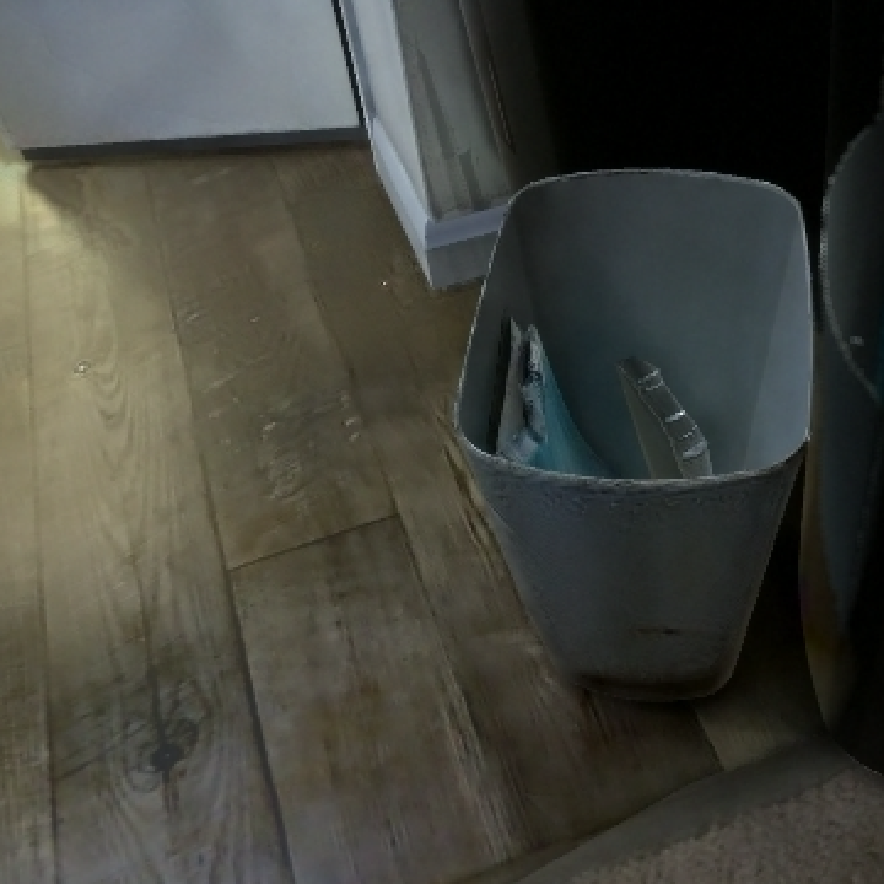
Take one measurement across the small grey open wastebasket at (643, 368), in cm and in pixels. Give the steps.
True span ≈ 37.3 cm
Edges: (574, 682), (688, 169)
Span in the image = √((688 - 574)² + (682 - 169)²) = 526 px
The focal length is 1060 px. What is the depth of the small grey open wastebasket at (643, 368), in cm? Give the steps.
Distance = focal length · true span / span in the image = 1060 · 37.3 / 526 = 75.2 cm
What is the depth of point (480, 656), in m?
0.842
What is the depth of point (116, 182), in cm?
133.0
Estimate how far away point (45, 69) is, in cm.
125.0
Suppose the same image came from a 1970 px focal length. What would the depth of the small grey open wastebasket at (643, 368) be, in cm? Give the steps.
Distance = focal length · true span / span in the image = 1970 · 37.3 / 526 = 139.7 cm
